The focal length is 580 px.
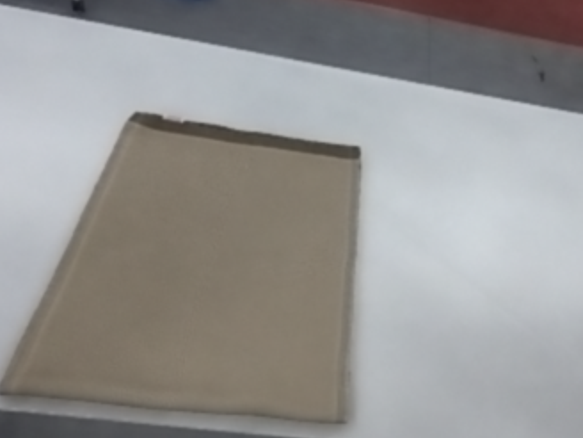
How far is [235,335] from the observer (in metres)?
0.674

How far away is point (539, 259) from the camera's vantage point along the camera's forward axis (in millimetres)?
772

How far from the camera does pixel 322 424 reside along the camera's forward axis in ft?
2.072

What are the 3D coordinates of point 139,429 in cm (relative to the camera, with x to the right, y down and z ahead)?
(-31.8, 45.1, 140.0)

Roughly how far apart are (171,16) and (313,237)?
181.1cm

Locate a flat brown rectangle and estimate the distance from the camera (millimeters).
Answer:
(153,314), 682 millimeters

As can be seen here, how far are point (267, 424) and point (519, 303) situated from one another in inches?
13.59

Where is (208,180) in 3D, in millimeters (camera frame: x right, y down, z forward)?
(-106, -53, 795)

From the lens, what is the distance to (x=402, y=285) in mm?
733

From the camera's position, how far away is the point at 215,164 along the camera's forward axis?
31.98 inches

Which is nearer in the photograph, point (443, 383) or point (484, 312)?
point (443, 383)

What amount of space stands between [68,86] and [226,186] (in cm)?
29.1

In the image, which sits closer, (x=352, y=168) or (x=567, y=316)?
(x=567, y=316)

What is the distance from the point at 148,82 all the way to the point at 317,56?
144.0 centimetres

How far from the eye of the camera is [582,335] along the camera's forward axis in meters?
0.708

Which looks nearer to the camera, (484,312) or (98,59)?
(484,312)

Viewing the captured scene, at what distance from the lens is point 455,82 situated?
2228mm

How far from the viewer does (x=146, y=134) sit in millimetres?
833
